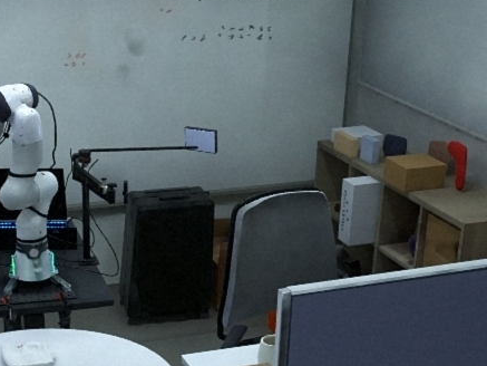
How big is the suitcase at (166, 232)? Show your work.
Physical span: about 69.4 cm
Edge pixels: (164, 316), (168, 187)
Apparent span = sqrt((168 - 164)^2 + (316 - 187)^2) = 129 px
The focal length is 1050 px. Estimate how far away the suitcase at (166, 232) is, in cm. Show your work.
Depth = focal length * physical span / apparent span = 1050 * 69.4 / 129 = 564.9 cm
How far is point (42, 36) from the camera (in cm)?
538.1
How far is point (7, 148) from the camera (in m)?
5.574
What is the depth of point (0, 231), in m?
4.338
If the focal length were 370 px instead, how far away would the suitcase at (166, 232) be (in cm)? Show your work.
Depth = focal length * physical span / apparent span = 370 * 69.4 / 129 = 199.1 cm
